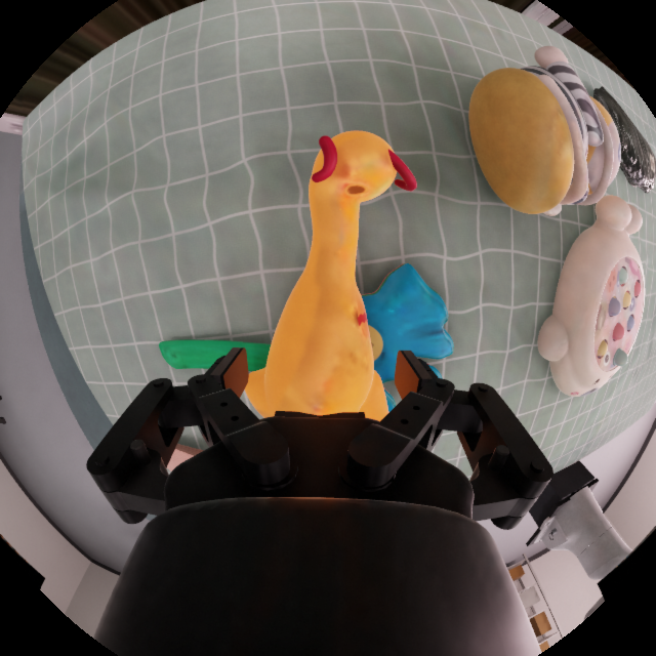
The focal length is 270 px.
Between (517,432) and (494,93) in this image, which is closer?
(517,432)

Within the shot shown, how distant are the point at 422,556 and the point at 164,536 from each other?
0.103ft

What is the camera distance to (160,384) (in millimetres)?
94

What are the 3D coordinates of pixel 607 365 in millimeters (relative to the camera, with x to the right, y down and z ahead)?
(338, 45, 195)

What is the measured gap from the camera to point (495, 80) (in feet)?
0.327

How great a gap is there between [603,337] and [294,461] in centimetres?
33.6

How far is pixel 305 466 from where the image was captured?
6.4 centimetres

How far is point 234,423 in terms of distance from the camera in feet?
0.231

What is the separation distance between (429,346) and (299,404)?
0.120 metres

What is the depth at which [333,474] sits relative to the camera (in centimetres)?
6.1

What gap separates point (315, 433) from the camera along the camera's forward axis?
0.077 m

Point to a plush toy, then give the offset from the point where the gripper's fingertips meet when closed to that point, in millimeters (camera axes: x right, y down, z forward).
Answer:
(529, 114), offset (130, -153, -60)

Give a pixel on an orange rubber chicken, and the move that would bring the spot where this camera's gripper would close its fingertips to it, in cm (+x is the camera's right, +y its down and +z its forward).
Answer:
(313,328), offset (-0.5, -1.9, -0.6)

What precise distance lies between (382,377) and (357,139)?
0.177 m

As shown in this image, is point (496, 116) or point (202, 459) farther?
point (496, 116)

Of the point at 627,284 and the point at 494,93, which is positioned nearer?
the point at 494,93

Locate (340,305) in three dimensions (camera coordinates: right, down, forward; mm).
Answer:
(7, -12, 151)

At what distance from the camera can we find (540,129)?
96 mm

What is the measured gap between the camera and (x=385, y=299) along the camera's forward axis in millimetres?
202
